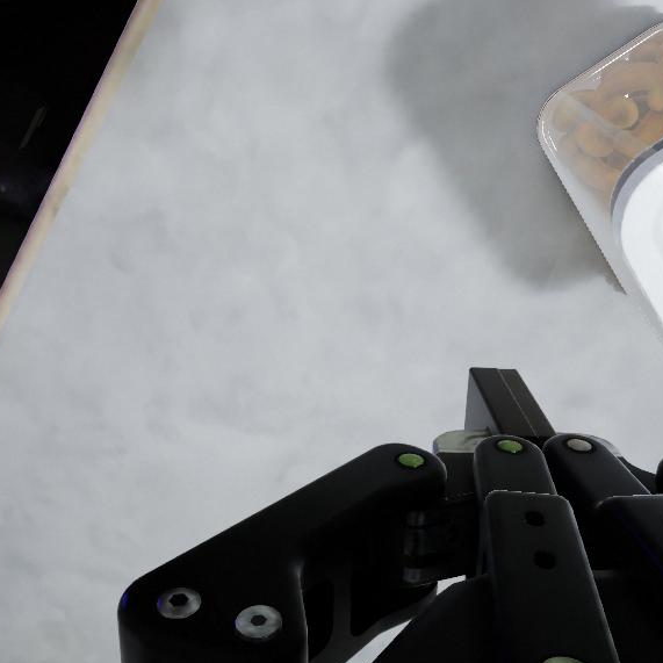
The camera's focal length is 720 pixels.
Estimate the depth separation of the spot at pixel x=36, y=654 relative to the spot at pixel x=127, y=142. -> 202 mm
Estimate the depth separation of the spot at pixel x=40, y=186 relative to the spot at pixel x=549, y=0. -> 836 mm
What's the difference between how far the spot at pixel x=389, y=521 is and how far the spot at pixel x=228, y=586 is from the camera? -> 29 mm
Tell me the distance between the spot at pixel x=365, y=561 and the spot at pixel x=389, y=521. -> 15 mm
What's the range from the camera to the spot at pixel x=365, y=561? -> 128 mm
